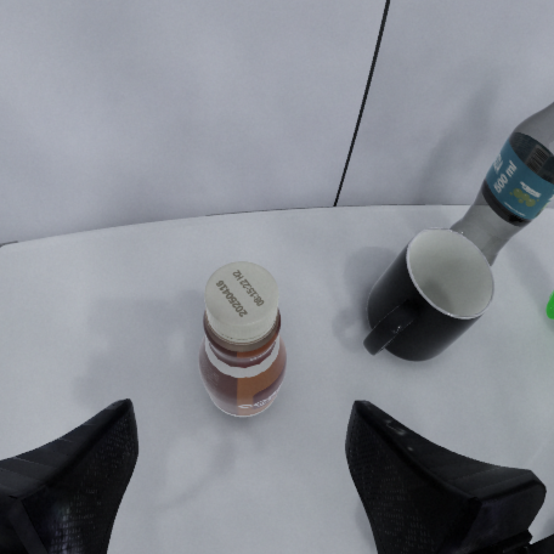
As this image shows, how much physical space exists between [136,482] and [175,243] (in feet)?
0.76

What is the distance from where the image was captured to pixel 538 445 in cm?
27.0

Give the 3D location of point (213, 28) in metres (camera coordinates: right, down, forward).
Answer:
(-0.040, -0.172, 0.202)

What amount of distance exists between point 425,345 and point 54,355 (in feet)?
1.09

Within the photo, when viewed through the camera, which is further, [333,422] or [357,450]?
[333,422]

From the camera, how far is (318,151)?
1.053 feet

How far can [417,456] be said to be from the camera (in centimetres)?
7.4

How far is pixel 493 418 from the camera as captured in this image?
0.28 meters

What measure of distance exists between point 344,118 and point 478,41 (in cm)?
14.4

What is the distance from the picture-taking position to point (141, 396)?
0.896ft

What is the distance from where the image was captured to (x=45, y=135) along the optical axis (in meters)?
0.24

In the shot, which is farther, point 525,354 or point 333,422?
point 525,354

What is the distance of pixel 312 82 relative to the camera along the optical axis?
0.834 feet

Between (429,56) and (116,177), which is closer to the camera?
(429,56)

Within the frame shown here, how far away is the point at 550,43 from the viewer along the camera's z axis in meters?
0.22

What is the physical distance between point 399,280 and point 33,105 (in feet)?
1.05

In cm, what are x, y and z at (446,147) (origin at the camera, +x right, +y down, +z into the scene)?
(18.2, -13.8, 33.5)
